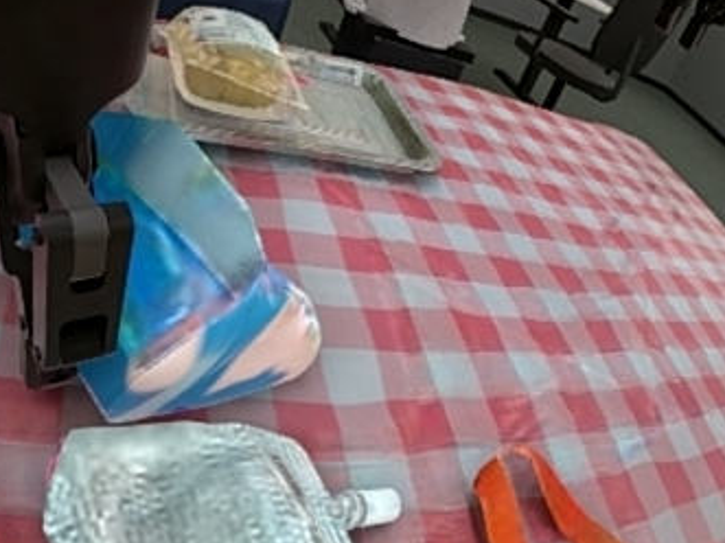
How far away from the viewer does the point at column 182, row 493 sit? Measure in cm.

19.0

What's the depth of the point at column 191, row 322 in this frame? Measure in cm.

20.1

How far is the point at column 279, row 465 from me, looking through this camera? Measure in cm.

21.9

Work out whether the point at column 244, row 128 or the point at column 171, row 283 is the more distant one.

point at column 244, row 128

